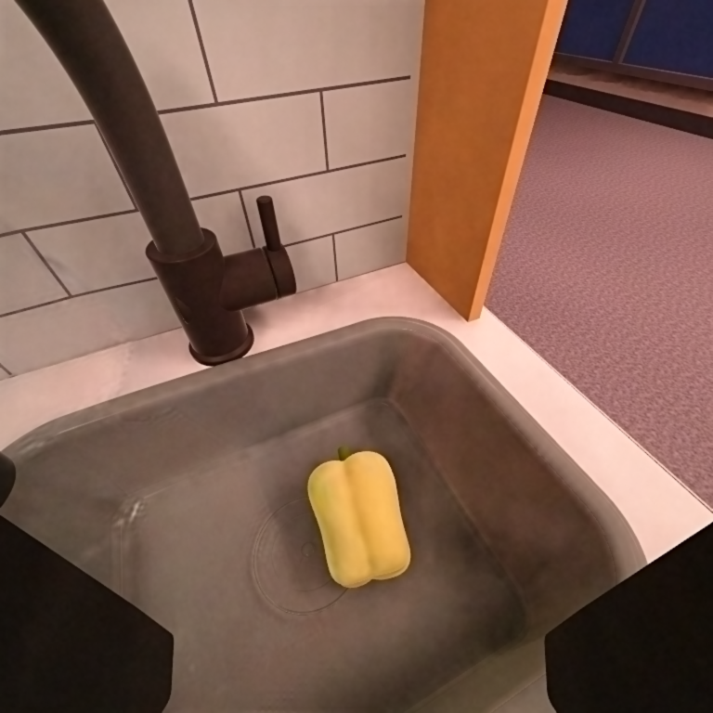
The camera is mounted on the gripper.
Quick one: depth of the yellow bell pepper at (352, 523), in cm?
16.9 centimetres.
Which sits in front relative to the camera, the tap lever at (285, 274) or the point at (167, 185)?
The point at (167, 185).
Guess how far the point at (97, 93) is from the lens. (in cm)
11.8 centimetres.
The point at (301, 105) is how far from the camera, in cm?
17.8 centimetres.
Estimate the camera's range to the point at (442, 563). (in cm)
19.2 centimetres.
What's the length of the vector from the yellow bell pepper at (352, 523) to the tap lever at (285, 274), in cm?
12.6 centimetres.
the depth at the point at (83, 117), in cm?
14.8 centimetres.
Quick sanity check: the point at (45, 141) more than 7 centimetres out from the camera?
Yes.
